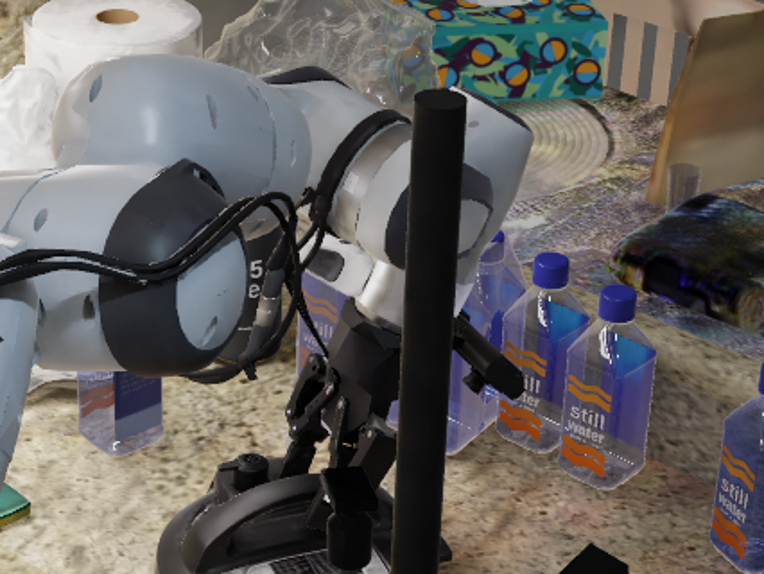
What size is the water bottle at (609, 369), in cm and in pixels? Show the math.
True size ≈ 18.2 cm
Endpoints: (596, 487), (620, 285)
Apparent size = √((620 - 596)² + (487 - 285)²) = 203 px
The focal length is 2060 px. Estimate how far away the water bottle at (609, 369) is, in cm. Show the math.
Distance = focal length × true size / apparent size = 2060 × 18.2 / 203 = 184.7 cm
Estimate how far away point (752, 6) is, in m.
2.28
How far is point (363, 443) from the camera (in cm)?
155.0
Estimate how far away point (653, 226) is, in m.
1.87
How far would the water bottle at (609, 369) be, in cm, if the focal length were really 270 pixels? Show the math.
Distance = focal length × true size / apparent size = 270 × 18.2 / 203 = 24.2 cm
